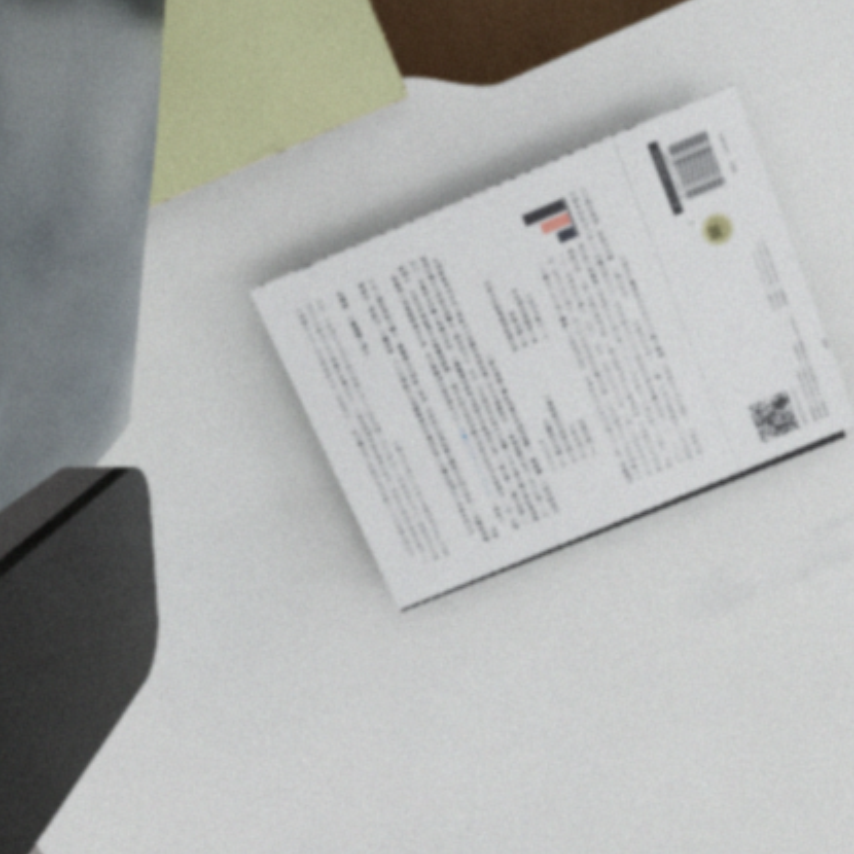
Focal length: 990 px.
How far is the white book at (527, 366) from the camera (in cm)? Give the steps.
Actual span ≈ 25.6 cm
Opposite edges: (325, 453), (796, 253)
Apparent span = √((796 - 325)² + (453 - 253)²) = 512 px
Distance = focal length × actual span / apparent span = 990 × 25.6 / 512 = 49.5 cm
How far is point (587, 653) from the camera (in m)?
0.586
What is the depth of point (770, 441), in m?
0.508
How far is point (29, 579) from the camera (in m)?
0.074
